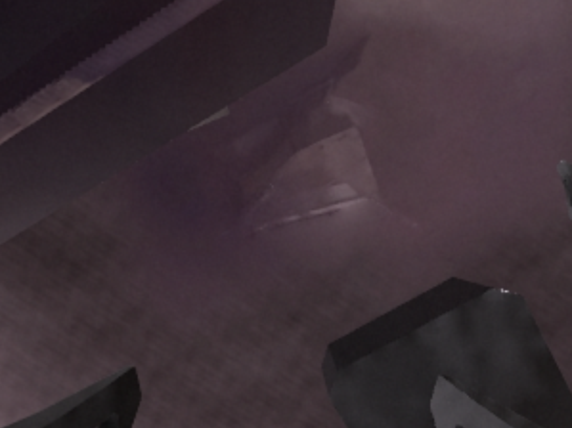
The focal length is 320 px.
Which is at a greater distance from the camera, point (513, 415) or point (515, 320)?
point (515, 320)

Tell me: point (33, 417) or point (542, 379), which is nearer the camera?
point (33, 417)

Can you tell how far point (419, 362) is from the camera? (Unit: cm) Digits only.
83.0

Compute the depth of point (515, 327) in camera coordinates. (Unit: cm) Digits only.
83.9

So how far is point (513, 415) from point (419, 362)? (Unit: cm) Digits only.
91.9

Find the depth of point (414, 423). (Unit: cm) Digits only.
81.4

